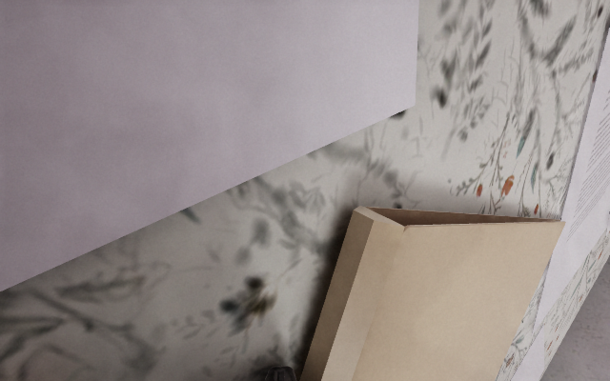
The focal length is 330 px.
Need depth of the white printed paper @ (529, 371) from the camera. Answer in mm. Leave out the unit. 406
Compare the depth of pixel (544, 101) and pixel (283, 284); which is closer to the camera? pixel (283, 284)
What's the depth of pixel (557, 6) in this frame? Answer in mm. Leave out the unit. 131
